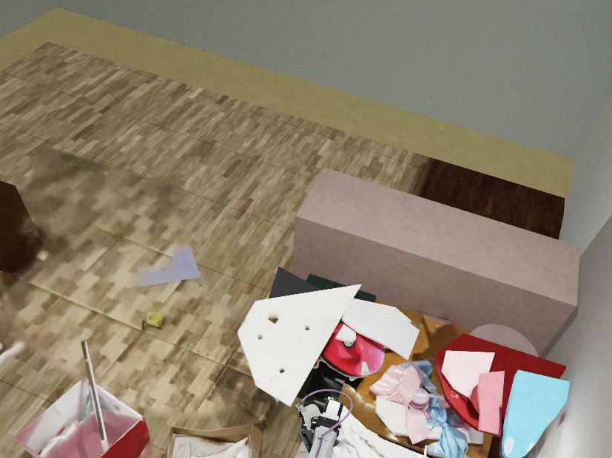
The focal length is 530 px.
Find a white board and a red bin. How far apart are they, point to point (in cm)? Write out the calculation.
White board: pixel (302, 334), depth ≈ 199.4 cm
Red bin: pixel (79, 444), depth ≈ 220.3 cm
Difference in the image plane ≈ 106.3 cm
Depth difference = 220.3 - 199.4 = 20.9 cm
Distance = sqrt(difference in the image plane^2 + depth difference^2) = sqrt(106.3^2 + 20.9^2) = 108.3 cm
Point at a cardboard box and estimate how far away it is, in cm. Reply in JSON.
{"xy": [257, 439], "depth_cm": 220.4}
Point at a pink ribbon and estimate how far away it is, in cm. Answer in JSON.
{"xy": [396, 377], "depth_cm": 204.6}
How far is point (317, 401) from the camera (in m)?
2.037
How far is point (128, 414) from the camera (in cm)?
203.8
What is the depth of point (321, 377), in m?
2.058
